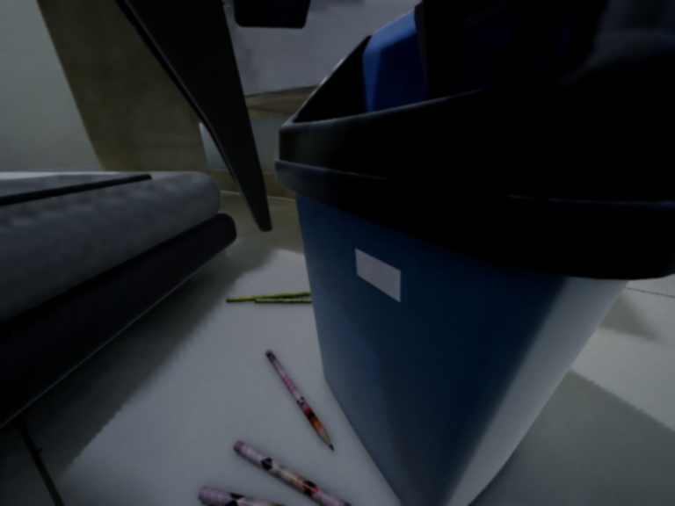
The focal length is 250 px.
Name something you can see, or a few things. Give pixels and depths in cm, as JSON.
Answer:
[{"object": "pink pencil", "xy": [281, 474], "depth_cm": 19.1}, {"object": "yellow pencil", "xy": [235, 299], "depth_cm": 40.9}]

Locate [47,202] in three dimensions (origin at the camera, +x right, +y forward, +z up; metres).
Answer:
(-0.274, 0.236, 0.048)

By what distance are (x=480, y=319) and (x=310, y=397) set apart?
0.230m

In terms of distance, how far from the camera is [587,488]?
187 millimetres

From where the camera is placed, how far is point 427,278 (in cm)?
9.2

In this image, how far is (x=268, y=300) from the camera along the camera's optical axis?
0.404 metres

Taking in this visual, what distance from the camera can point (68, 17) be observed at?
753mm

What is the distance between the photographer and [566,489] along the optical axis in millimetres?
187

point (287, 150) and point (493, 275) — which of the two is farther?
point (287, 150)

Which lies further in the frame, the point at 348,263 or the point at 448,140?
the point at 348,263

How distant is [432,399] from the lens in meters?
0.112

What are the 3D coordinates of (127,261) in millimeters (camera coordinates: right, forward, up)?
(-259, 308, -10)

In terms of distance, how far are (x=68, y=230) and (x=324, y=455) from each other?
307 millimetres

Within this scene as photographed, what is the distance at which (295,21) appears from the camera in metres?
0.146

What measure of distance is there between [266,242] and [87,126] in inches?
30.67

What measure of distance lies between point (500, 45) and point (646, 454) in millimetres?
332

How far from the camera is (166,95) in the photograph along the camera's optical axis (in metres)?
1.006

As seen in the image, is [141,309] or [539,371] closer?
[539,371]
